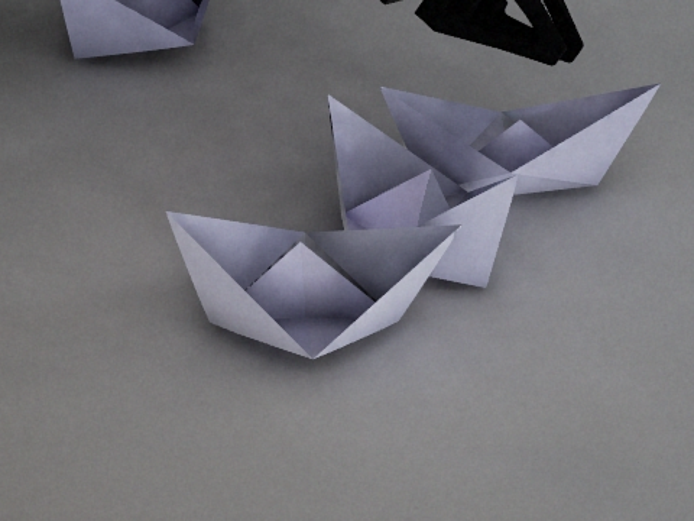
Report the depth value at the paper boat at pixel (435, 133).
Answer:
That's 1.54 m.
Report the depth value at pixel (370, 193).
Answer:
That's 1.55 m.
Report the depth value at pixel (357, 329).
Answer:
That's 1.43 m.
Report the depth value at pixel (412, 139).
Answer:
That's 1.56 m.
Report the depth value at pixel (380, 326).
Answer:
That's 1.46 m.
Report the depth value at pixel (379, 178).
Answer:
That's 1.55 m.
